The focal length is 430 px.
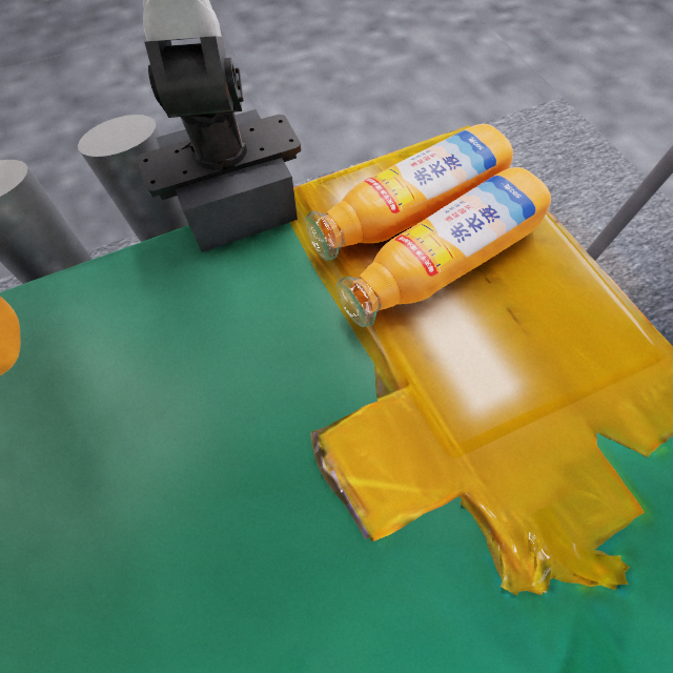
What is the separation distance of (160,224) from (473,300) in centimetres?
54.0

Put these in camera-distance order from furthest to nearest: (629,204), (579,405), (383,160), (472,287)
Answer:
1. (629,204)
2. (383,160)
3. (472,287)
4. (579,405)

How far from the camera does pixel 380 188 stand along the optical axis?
54.2 cm

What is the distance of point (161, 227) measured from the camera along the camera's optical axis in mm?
752

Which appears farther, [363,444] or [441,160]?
[441,160]

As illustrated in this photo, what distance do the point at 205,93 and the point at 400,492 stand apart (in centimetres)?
44.9

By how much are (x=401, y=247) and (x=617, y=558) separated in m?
0.382

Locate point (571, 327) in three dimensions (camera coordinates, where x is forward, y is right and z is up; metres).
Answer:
(0.528, 0.287, 0.011)

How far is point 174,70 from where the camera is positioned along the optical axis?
0.416 meters

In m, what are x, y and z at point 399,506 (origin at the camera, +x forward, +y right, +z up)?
(0.441, 0.064, -0.174)

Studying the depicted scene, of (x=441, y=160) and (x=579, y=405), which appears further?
(x=441, y=160)

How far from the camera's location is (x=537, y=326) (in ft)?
1.734

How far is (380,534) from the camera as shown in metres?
0.429

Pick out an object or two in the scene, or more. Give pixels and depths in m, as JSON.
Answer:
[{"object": "orange bottle", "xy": [402, 270], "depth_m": 0.487}]

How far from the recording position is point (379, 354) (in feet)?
1.695

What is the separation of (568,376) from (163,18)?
1.816ft

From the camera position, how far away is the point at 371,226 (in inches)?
21.13

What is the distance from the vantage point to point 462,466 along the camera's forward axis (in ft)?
1.503
